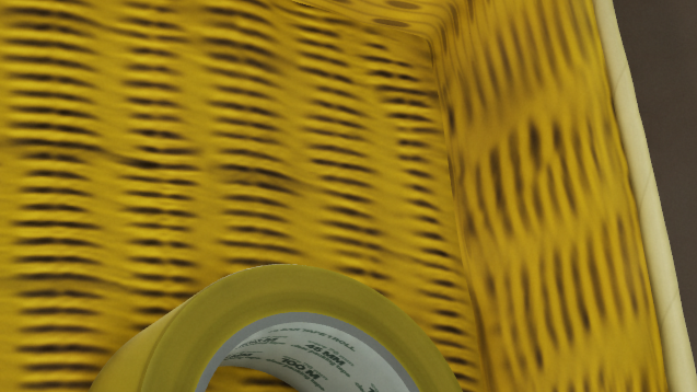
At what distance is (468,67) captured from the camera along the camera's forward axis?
0.612 metres

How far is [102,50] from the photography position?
1.807 ft

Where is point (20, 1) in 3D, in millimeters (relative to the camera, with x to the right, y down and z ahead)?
(-102, -61, 541)

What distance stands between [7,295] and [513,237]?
178 mm

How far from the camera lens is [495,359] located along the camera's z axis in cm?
58.1

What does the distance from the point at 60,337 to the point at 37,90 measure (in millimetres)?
79

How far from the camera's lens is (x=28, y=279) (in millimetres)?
509

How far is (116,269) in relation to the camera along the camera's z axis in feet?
1.721

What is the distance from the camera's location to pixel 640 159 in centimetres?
57.0

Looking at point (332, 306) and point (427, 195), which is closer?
point (332, 306)

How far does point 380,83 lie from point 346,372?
12.6cm

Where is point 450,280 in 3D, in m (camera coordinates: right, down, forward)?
(0.035, 0.029, 0.590)

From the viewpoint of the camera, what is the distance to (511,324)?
1.905 feet

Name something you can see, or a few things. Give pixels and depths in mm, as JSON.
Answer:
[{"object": "yellow tape", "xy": [339, 336], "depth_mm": 504}]

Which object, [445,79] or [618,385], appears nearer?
[618,385]

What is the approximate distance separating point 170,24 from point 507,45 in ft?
0.393

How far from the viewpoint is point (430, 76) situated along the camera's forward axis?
618mm

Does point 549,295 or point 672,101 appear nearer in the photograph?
point 549,295
